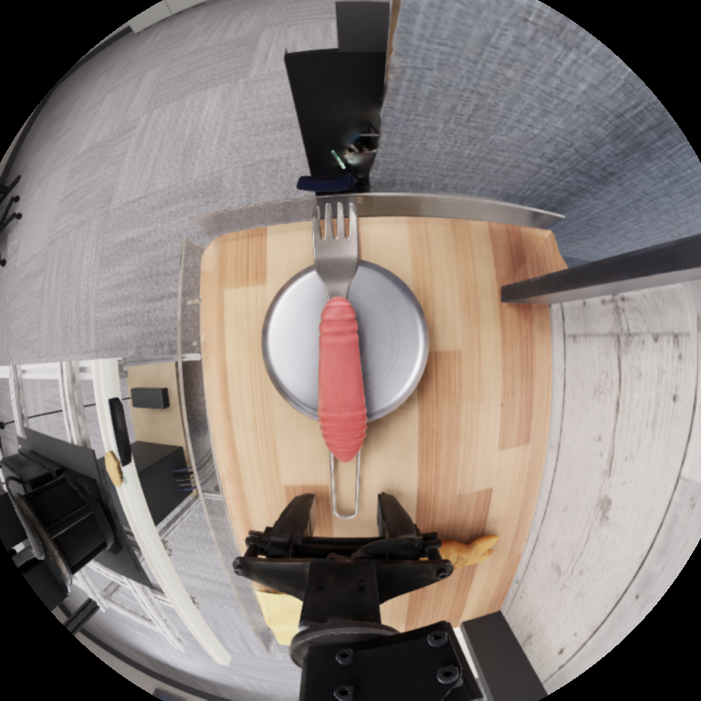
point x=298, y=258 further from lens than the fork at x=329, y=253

yes

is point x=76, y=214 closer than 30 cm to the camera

no

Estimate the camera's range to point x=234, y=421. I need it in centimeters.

16.7

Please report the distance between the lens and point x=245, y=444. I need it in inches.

6.6

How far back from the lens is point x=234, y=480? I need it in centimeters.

16.8

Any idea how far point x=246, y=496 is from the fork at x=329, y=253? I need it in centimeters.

17.1

